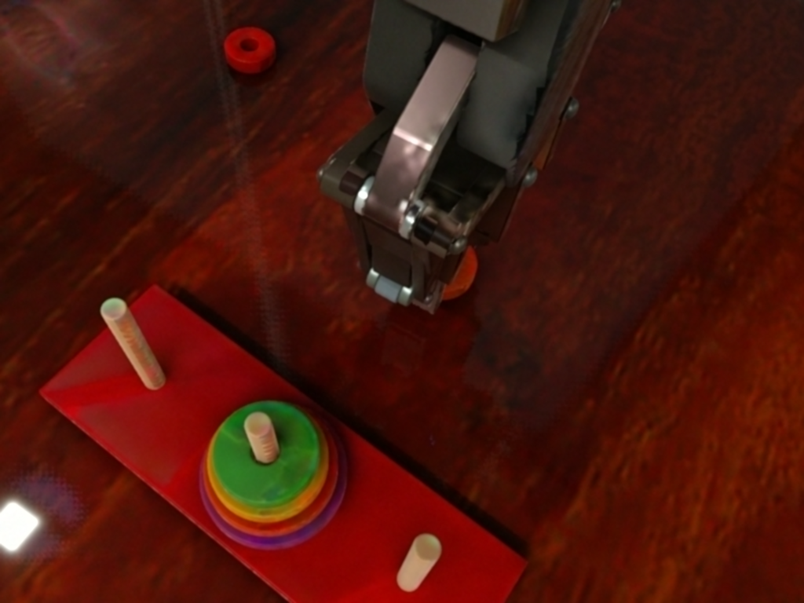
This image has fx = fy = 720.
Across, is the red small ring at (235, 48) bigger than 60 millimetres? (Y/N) N
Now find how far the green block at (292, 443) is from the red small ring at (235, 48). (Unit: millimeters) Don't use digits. two hundred twenty-one millimetres
